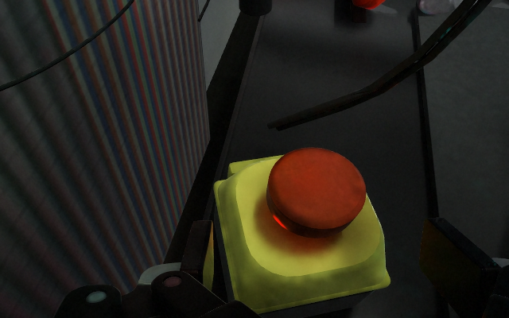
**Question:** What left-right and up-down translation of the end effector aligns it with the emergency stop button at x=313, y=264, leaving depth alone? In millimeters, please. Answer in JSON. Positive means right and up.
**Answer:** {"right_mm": 3, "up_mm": -24}

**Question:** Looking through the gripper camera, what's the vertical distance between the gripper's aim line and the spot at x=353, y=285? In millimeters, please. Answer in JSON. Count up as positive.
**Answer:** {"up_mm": -41}

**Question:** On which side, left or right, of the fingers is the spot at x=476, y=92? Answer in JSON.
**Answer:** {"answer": "right"}

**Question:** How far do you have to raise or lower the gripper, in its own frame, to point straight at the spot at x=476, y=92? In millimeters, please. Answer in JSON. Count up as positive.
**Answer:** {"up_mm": 27}

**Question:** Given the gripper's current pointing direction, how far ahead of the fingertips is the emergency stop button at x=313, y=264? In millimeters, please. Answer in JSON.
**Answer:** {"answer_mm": 13}

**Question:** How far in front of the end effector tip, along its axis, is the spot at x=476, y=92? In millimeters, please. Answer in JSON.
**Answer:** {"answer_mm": 188}

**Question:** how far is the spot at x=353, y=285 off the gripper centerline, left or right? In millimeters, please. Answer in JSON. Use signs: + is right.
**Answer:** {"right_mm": 24}

